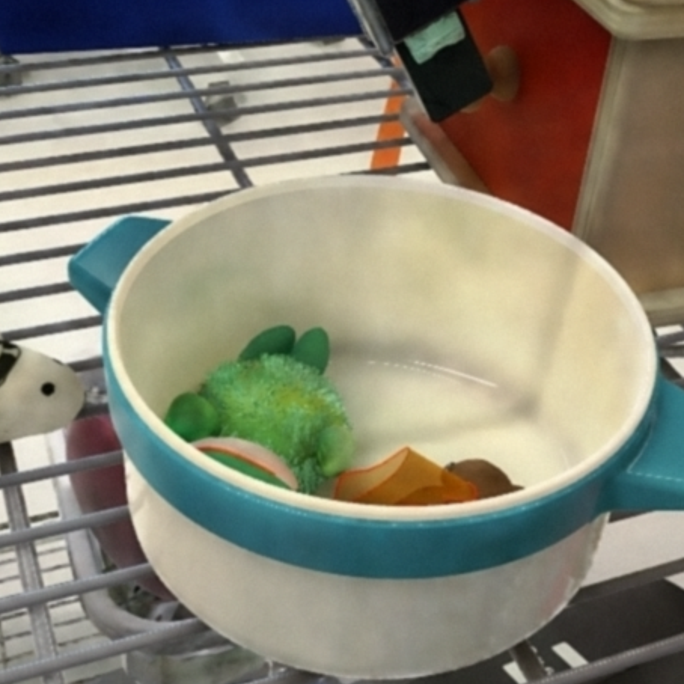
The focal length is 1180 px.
Query: Report the point-to-point distance between the spot at (x=651, y=619) and the spot at (x=327, y=112). Give it in centimeters.
Result: 129.5 cm
Query: Tell me the distance from the camera to the spot at (x=669, y=434). Give it in centimeters.
Result: 25.4 cm
Query: Find the distance between the spot at (x=225, y=255) and the spot at (x=433, y=282). Give it in centimeters.
Result: 6.1 cm
Query: If I'm looking through this camera, how far away is the spot at (x=327, y=112), in centimeters?
Result: 200.2 cm
